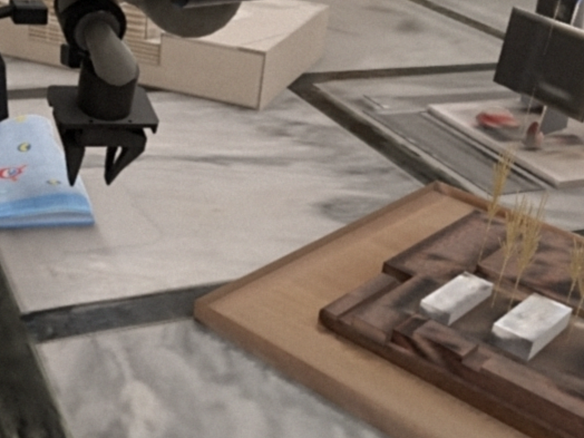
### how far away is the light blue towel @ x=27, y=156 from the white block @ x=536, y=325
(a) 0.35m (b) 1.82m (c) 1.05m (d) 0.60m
(d) 0.60m

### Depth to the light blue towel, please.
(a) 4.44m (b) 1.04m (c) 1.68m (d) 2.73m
(b) 1.04m

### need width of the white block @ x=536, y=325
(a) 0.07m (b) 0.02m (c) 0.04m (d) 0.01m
(c) 0.04m

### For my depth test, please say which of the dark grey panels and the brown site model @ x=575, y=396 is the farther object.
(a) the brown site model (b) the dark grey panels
(b) the dark grey panels

